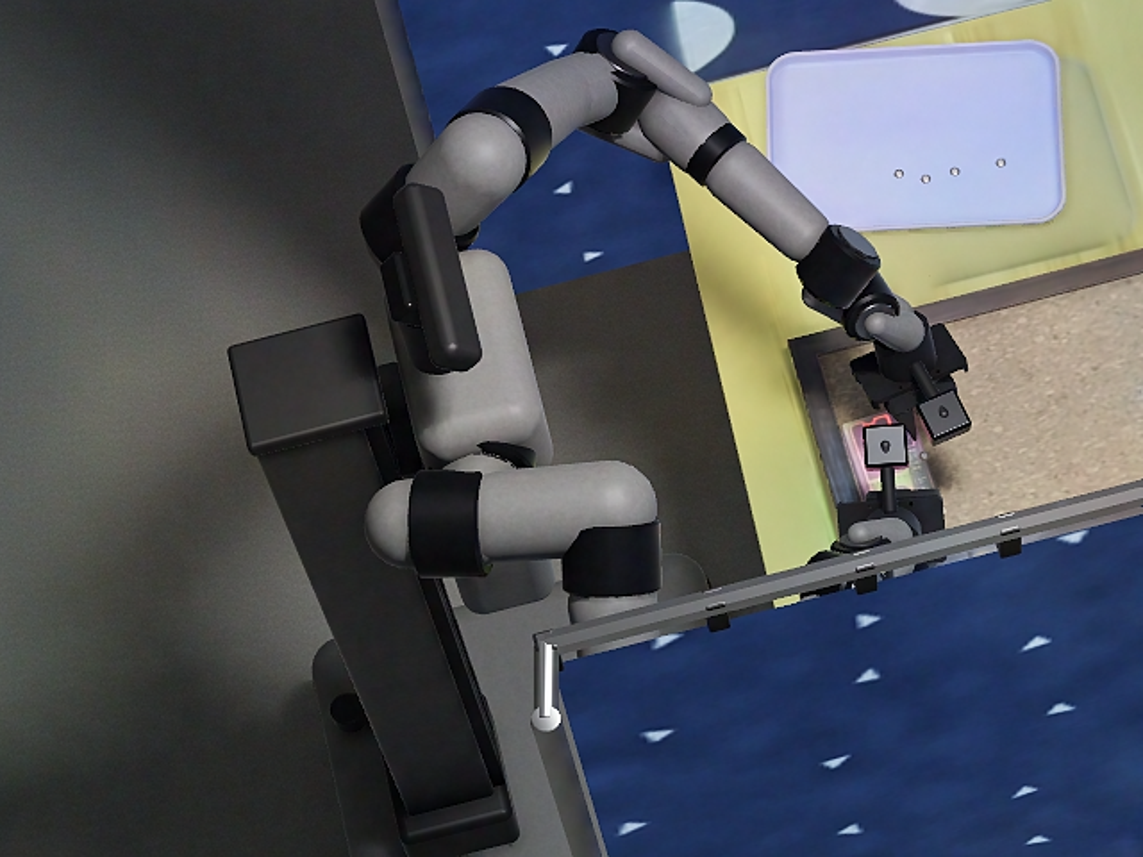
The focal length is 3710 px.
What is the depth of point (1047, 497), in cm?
367.7
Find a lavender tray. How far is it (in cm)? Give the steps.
Location: (838, 111)
Endpoints: (766, 144), (1062, 130)
Size in the image = √((1062 − 766)² + (144 − 130)²) = 296 px
Physical size ≈ 30.8 cm
Distance from the camera = focal length × physical size / size in the image = 3710 × 30.8 / 296 = 386.0 cm
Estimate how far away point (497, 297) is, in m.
3.319
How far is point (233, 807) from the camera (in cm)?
445.5
